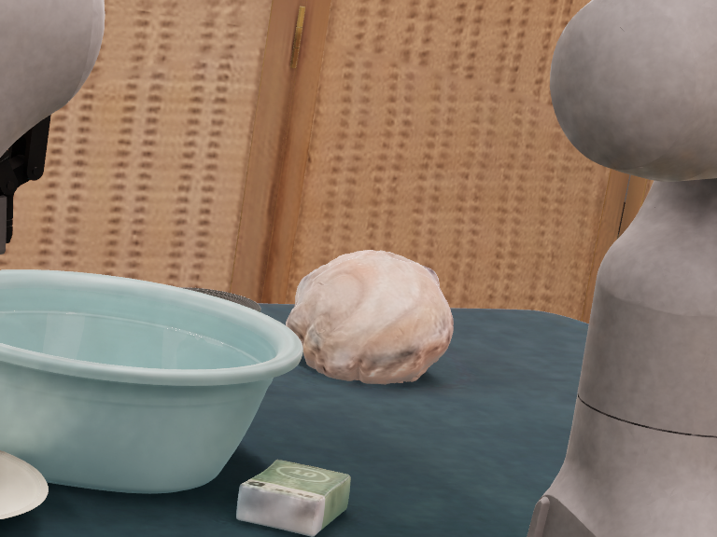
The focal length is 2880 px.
### Depth of the pink bath puff at column 363, row 330 minus depth of the spot at column 661, row 493? No need to be exact.
2 feet

### Depth to the spot at column 269, row 328, please. No need to be exact.
6 feet

### Distance of the spot at column 661, row 493 relative to the pink bath puff at column 363, row 330? No need to be exact.
2 feet

### For the spot at column 572, row 147 and the spot at column 665, row 231, which is farther from the camera?
the spot at column 572, row 147

### Work out how far the spot at column 572, row 147 is from the spot at column 665, row 231. No need to be exact.
5 feet

